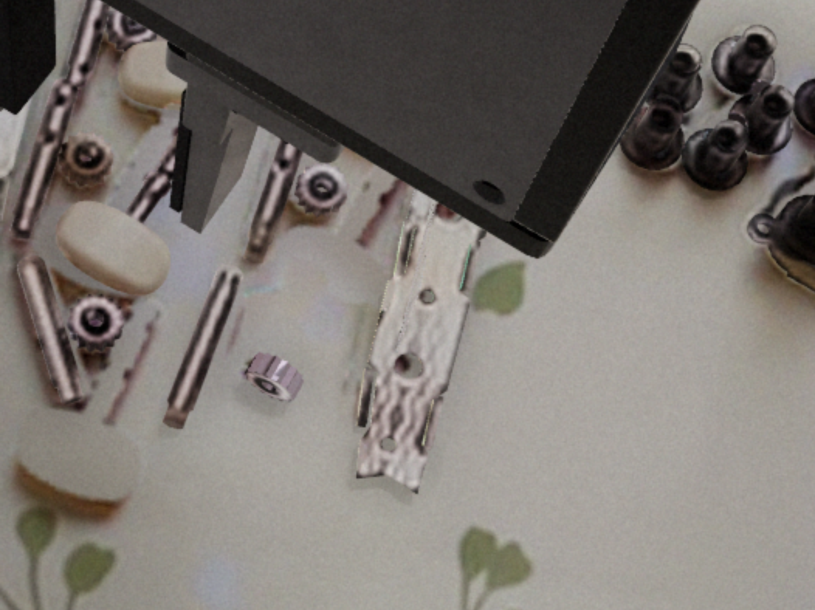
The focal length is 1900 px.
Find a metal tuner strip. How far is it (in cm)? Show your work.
Location: (433, 327)
Edges: (380, 476), (447, 221)
Span in the image = sqrt((447 - 380)**2 + (476 - 221)**2) = 264 px
Real span ~ 5.5 cm
Depth = focal length * real span / span in the image = 1900 * 5.5 / 264 = 39.6 cm
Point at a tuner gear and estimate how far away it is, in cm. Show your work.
Location: (85, 177)
Edges: (58, 158), (113, 158)
Span in the image = 113 - 58 = 55 px
Real span ~ 1.1 cm
Depth = focal length * real span / span in the image = 1900 * 1.1 / 55 = 38.0 cm
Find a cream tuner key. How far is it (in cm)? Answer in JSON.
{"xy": [126, 239], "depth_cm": 37.0}
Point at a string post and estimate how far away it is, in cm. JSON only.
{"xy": [264, 215], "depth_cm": 37.9}
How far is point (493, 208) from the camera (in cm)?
23.3
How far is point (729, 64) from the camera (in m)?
0.42
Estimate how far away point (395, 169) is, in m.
0.24
